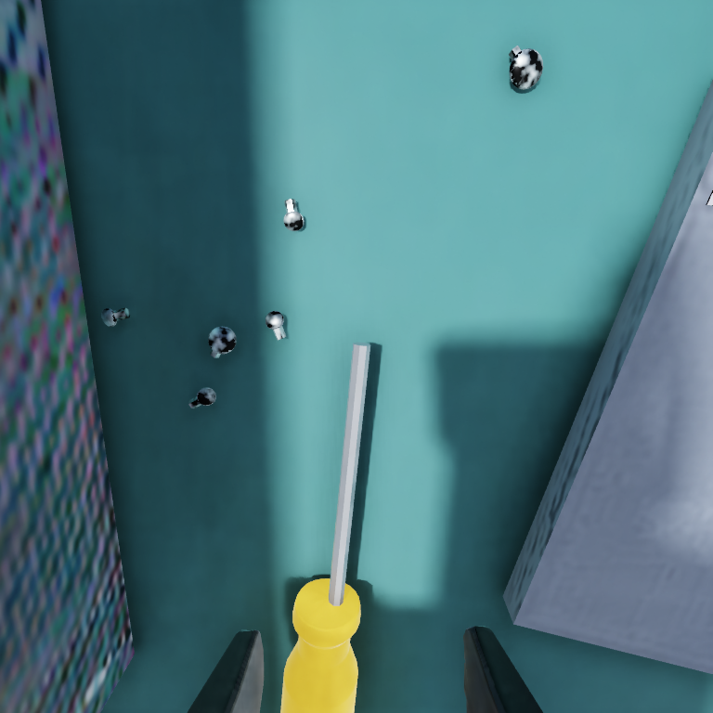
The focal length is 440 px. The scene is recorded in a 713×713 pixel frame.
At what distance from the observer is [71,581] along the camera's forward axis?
98 mm

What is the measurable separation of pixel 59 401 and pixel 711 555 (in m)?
0.15

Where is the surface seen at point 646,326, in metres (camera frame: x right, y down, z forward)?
(0.059, -0.006, 0.090)

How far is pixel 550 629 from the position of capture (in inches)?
4.26

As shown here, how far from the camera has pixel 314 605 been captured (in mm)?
106

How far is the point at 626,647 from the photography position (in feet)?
0.36

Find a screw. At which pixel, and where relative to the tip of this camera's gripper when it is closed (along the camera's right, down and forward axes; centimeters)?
(526, 67), offset (3.1, -12.0, -1.4)

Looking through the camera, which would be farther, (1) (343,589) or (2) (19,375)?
(1) (343,589)

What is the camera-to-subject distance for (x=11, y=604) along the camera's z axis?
8.1 cm

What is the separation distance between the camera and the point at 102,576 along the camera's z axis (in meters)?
0.11

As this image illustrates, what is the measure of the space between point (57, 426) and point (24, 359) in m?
0.02

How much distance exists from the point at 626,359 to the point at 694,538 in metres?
0.05

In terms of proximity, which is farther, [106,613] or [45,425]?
[106,613]

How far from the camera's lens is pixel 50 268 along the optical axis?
0.296 ft

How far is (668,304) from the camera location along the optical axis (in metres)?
0.09

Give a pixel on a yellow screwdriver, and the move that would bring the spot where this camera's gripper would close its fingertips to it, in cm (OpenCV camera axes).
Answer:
[311, 660], offset (-1.2, 0.8, 0.6)

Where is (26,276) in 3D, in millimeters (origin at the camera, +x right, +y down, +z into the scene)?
(-63, -15, 84)

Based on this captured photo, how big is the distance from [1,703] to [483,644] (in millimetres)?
90
